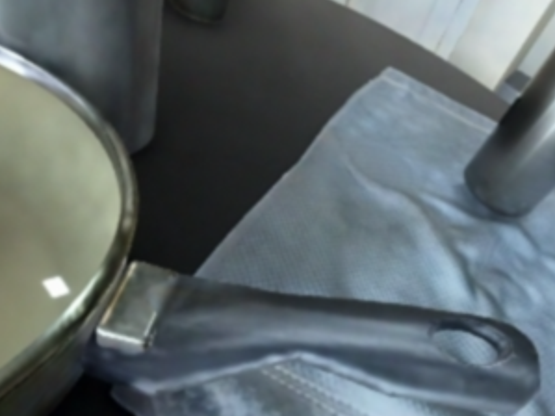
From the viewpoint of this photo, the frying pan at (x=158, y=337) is 163 millimeters away.
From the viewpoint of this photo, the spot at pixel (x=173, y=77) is 468 millimeters away.
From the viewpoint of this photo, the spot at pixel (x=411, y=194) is 423 millimeters away.
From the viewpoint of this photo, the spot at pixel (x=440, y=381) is 152 millimeters away.
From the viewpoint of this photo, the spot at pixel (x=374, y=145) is 487 millimeters away.
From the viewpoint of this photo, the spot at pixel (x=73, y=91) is 250 millimeters away.
